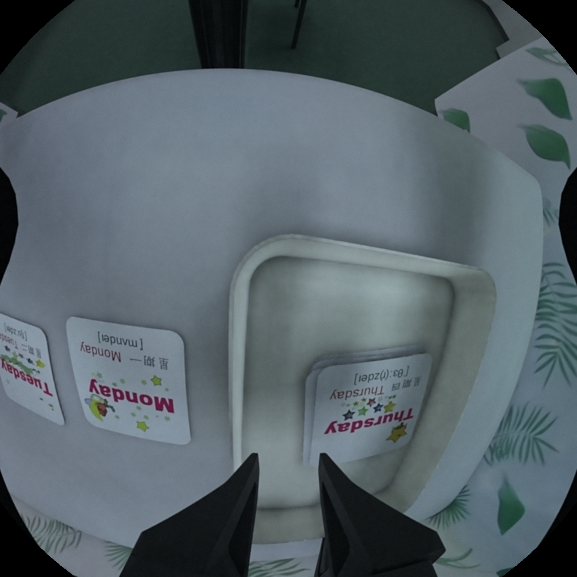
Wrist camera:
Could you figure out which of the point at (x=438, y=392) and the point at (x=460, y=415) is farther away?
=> point at (x=438, y=392)
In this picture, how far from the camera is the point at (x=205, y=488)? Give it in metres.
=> 0.171
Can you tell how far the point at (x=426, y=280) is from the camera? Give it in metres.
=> 0.169
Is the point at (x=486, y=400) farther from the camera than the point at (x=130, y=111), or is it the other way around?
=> point at (x=486, y=400)
